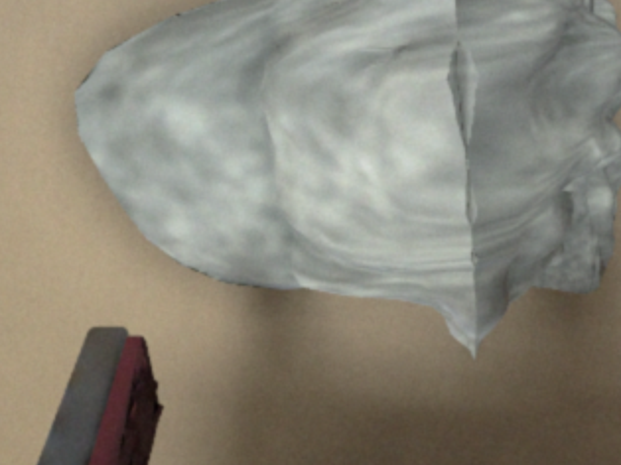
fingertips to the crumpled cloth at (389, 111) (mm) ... 43
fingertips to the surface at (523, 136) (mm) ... 40
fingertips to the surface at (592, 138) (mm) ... 56
